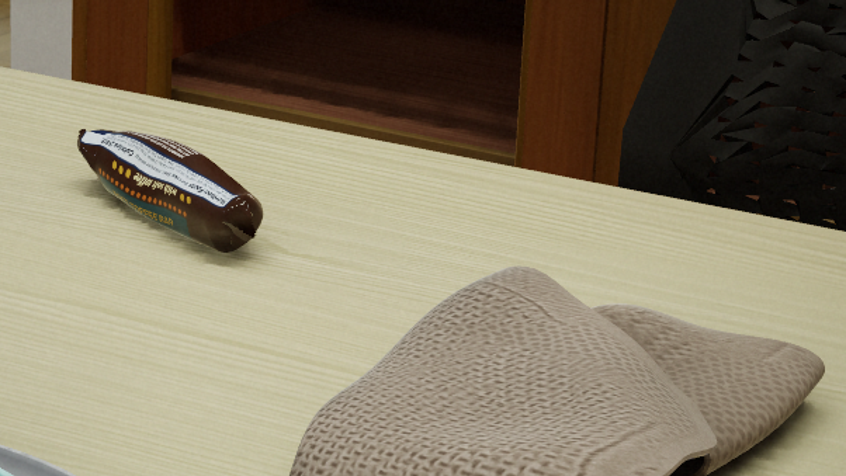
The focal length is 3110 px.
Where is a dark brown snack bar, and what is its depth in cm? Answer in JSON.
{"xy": [179, 173], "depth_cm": 126.6}
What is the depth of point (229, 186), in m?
1.247
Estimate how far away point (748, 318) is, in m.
1.201
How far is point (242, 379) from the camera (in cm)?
111.0
